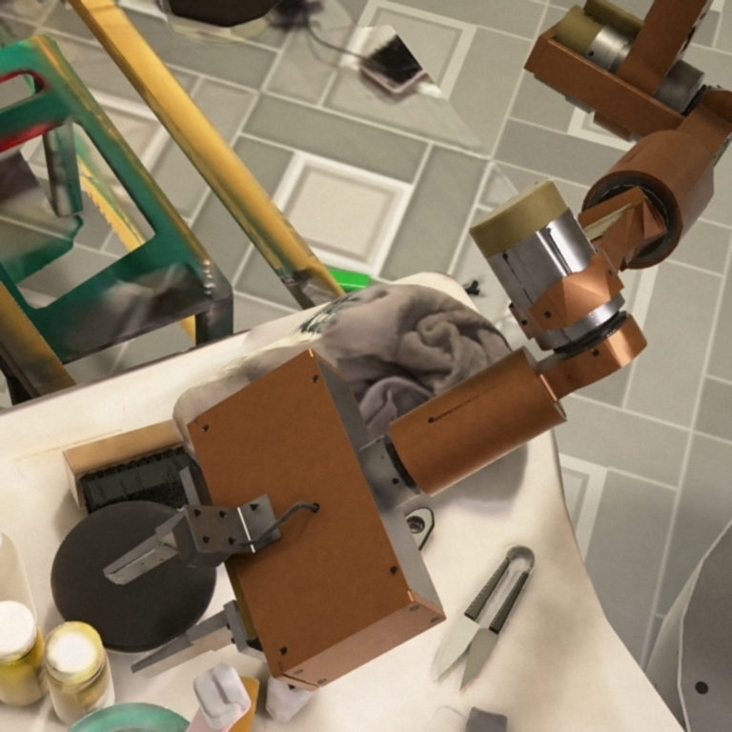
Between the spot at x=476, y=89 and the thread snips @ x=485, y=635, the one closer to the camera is the thread snips @ x=485, y=635.
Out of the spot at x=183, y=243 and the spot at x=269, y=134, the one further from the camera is the spot at x=269, y=134.
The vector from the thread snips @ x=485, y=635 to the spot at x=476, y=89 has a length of 4.8 feet.
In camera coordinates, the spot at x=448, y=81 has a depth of 7.2 feet.
